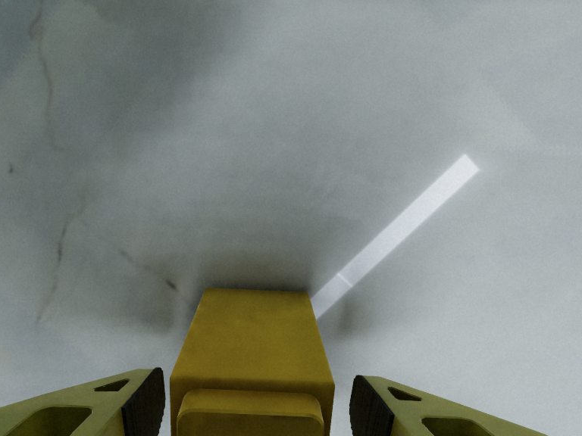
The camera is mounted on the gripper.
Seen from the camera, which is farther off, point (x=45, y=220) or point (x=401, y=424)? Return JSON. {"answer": "point (x=45, y=220)"}
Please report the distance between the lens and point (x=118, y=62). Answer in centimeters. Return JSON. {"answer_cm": 8.2}
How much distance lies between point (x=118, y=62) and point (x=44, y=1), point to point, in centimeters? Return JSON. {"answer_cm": 2.2}
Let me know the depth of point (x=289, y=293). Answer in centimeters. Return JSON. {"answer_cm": 9.8}
